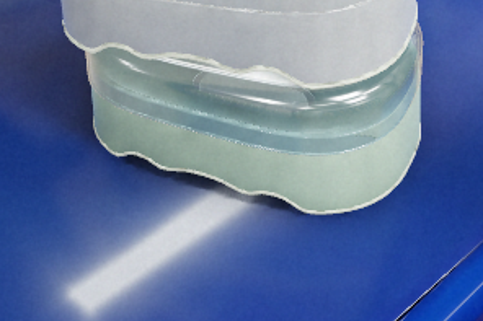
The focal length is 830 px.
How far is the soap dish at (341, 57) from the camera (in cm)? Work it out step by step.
True size ≈ 12.8 cm
Edge pixels: (63, 24), (414, 20)
Size in pixels = √((414 − 63)² + (24 − 20)²) = 351 px
Depth = focal length × true size / size in pixels = 830 × 12.8 / 351 = 30.3 cm
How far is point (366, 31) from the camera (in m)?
0.276
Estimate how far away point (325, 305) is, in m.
0.277
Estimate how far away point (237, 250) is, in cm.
29.9
